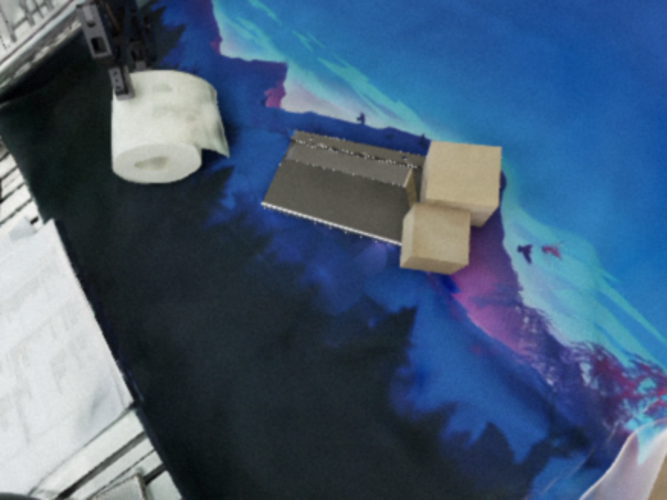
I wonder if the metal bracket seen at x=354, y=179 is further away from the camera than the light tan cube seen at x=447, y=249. yes
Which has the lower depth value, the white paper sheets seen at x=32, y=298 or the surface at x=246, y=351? the surface at x=246, y=351
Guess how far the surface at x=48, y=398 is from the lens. roughly 51.6 centimetres
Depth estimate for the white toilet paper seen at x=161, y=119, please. roughly 49.5 centimetres
